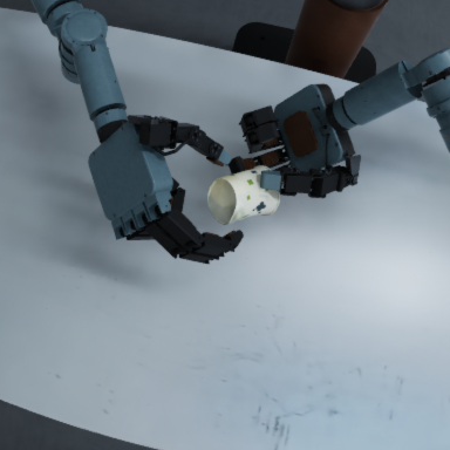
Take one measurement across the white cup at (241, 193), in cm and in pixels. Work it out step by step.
Actual span ≈ 5.7 cm
Edges: (235, 173), (249, 216)
Span in pixels = sqrt((249 - 235)^2 + (216 - 173)^2) = 45 px
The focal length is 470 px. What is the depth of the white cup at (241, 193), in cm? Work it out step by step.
Distance from the camera = focal length * actual span / span in pixels = 470 * 5.7 / 45 = 59.5 cm
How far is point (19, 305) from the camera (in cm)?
70.6
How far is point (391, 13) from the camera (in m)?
1.910
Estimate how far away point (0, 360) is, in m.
0.671
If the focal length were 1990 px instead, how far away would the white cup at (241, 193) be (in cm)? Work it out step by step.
Distance from the camera = focal length * actual span / span in pixels = 1990 * 5.7 / 45 = 252.1 cm
